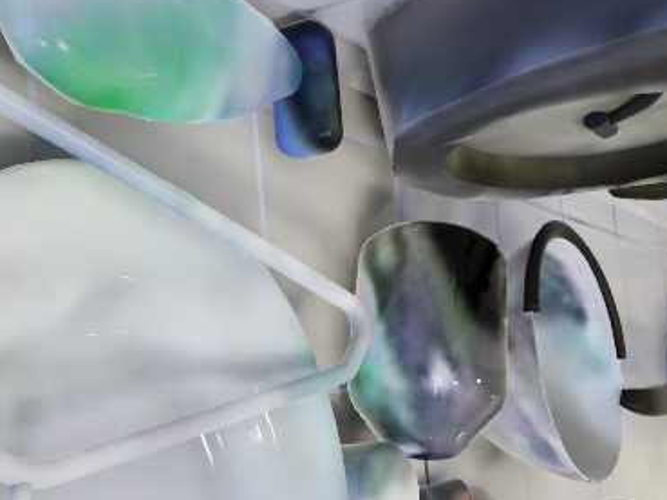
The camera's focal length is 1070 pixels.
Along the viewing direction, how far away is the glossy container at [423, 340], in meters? ~0.401 metres
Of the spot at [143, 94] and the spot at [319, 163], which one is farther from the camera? the spot at [319, 163]
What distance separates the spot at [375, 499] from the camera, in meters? ~0.374 metres
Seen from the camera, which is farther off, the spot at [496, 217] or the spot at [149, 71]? the spot at [496, 217]
